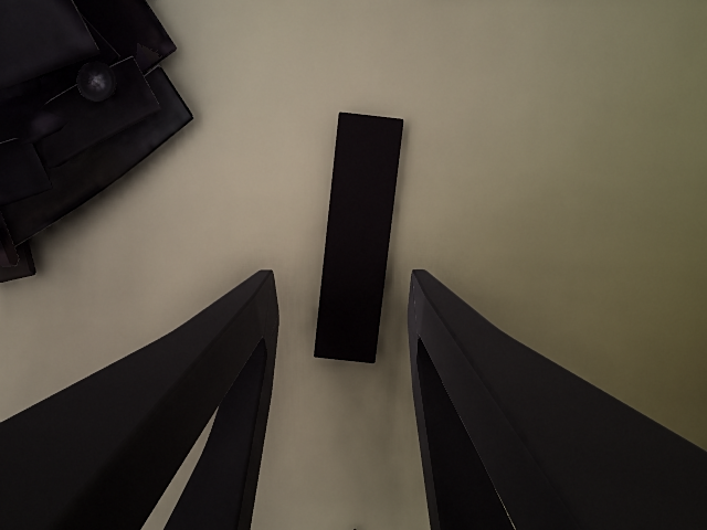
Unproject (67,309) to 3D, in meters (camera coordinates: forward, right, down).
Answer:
(0.104, -0.070, 0.011)

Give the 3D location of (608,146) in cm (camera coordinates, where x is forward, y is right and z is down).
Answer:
(9.9, 5.9, -2.8)

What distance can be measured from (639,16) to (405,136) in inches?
2.31

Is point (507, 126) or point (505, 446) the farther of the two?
point (507, 126)

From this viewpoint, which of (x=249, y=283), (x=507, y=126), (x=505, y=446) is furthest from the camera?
(x=507, y=126)

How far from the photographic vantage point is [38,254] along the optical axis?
103mm

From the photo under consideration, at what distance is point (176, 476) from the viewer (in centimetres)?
10.8

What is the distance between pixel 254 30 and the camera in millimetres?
97

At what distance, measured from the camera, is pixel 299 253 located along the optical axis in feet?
0.336

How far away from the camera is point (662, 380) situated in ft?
0.345

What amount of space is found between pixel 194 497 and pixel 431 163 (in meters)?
0.082

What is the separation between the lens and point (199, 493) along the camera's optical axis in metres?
0.070

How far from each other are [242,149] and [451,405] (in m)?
0.072

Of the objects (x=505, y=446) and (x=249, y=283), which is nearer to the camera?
(x=505, y=446)

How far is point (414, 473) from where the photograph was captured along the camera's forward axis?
108 millimetres

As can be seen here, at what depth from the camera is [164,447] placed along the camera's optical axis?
0.139ft

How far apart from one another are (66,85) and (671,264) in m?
0.145

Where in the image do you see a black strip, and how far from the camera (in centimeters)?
(343,321), 10.2 centimeters
